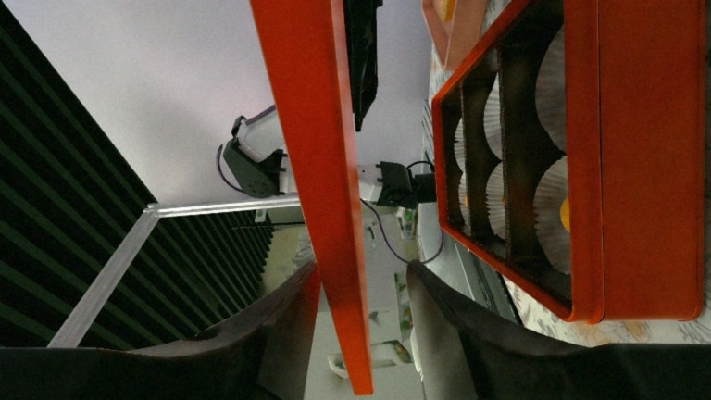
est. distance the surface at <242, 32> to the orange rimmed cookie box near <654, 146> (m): 0.786
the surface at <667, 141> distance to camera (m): 0.146
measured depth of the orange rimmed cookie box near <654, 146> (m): 0.146
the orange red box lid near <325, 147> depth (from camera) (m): 0.076
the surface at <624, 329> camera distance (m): 0.202
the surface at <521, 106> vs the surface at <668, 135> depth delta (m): 0.100
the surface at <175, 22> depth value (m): 0.684
